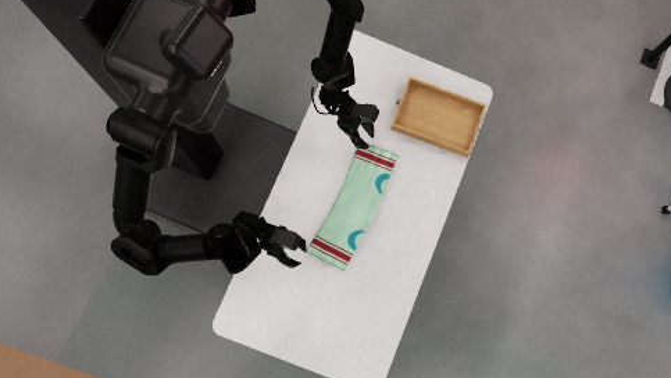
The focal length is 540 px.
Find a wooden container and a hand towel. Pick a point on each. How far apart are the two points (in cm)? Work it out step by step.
Wooden container: pixel (445, 121), depth: about 196.3 cm
Hand towel: pixel (366, 181), depth: about 189.1 cm
Gap across the image: about 36.5 cm
Depth gap = 196.3 - 189.1 = 7.2 cm
Straight-line distance = sqrt(gap across the image^2 + depth gap^2) = sqrt(36.5^2 + 7.2^2) = 37.2 cm
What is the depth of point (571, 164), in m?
2.865
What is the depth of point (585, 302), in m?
2.758
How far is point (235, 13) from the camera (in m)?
1.457
